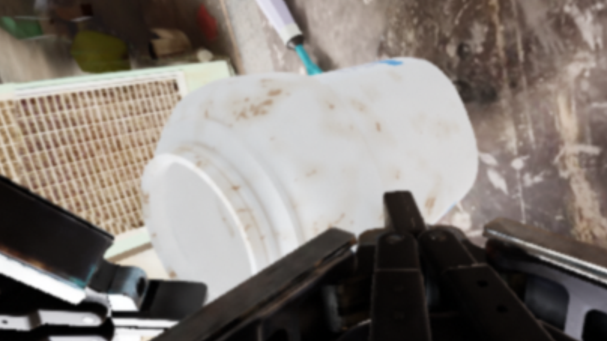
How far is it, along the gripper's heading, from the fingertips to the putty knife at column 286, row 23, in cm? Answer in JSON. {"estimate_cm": 27.8}
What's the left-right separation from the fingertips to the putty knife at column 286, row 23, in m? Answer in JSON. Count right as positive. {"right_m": -0.073}
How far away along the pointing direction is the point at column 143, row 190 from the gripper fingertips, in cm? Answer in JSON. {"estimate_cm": 2.7}
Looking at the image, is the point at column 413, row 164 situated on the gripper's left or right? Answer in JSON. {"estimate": "right"}
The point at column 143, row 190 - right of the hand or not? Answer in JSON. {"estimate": false}
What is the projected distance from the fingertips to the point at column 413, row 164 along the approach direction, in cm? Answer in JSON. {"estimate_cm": 4.1}
